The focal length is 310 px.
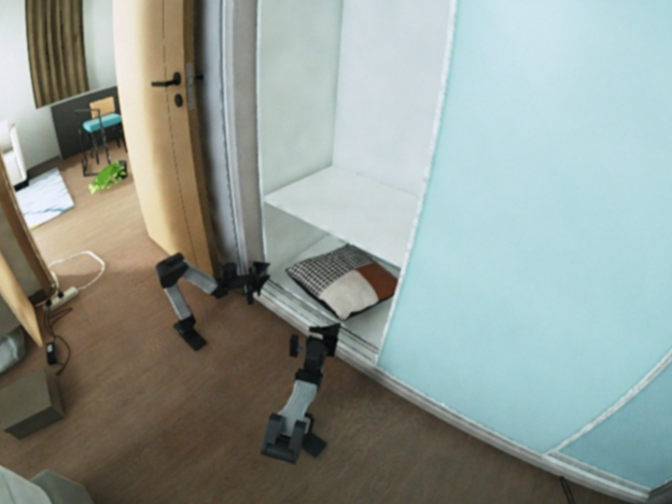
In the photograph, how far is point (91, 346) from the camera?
3.564 feet

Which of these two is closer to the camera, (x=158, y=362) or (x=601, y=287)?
(x=601, y=287)

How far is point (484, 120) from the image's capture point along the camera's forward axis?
526 millimetres

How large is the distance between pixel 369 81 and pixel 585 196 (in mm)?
1016

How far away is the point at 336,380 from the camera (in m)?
1.159

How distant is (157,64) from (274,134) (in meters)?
0.560

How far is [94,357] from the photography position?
1048 millimetres

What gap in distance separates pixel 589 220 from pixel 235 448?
1.211 meters

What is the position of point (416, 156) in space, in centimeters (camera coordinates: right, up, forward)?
(34.3, 40.2, 123.6)

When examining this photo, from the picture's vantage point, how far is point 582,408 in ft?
2.072

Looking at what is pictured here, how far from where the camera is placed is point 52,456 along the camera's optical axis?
638mm

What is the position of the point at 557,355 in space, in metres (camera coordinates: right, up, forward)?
(0.582, -0.278, 0.636)

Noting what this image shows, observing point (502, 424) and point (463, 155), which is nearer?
point (463, 155)

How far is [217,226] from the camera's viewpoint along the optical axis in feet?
4.397

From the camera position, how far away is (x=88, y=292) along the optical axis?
1.335 metres

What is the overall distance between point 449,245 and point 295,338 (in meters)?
0.574

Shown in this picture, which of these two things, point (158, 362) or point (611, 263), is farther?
point (158, 362)
